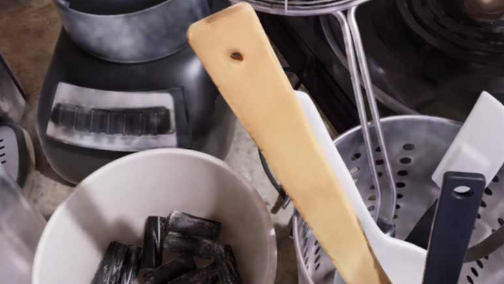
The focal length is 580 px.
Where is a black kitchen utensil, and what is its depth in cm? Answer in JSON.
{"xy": [449, 247], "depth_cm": 24.7}
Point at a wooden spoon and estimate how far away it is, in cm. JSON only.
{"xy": [298, 168], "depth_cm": 24.8}
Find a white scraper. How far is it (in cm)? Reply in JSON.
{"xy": [489, 150], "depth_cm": 27.7}
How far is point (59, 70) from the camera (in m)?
0.460
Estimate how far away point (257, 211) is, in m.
0.392
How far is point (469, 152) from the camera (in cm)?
28.2
